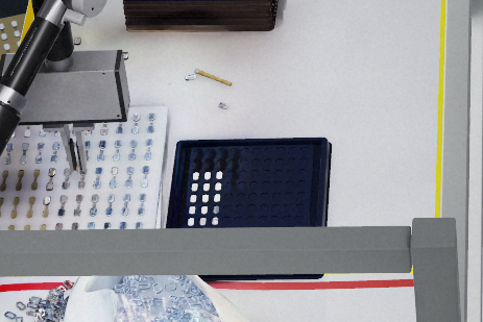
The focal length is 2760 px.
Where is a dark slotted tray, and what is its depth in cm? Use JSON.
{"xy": [299, 186], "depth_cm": 350.9}
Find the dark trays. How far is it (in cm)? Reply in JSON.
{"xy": [214, 21], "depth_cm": 378.7}
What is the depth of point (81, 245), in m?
2.061
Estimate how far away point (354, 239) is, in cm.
203.4
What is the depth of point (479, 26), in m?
3.144
